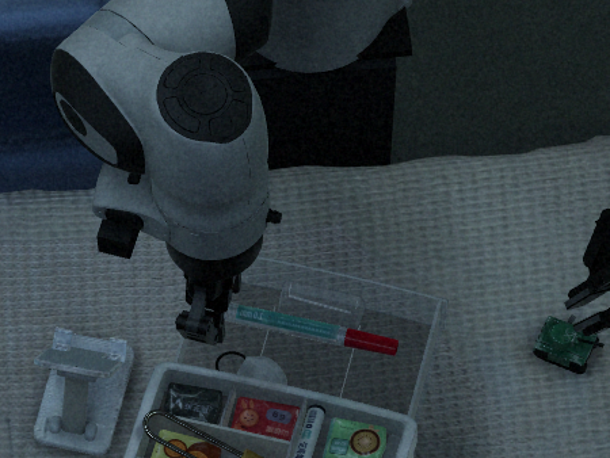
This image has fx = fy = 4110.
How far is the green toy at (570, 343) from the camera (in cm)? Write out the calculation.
True span ≈ 4.7 cm
Opposite edges: (541, 329), (590, 353)
Apparent span = √((590 − 541)² + (353 − 329)²) = 55 px
Depth = focal length × true span ÷ apparent span = 4110 × 4.7 ÷ 55 = 351.2 cm
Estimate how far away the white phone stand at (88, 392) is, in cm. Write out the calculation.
True span ≈ 6.8 cm
Opposite edges: (46, 384), (123, 400)
Apparent span = √((123 − 46)² + (400 − 384)²) = 79 px
Depth = focal length × true span ÷ apparent span = 4110 × 6.8 ÷ 79 = 353.8 cm
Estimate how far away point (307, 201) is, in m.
3.607
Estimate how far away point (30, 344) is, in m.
3.542
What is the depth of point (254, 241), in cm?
307.7
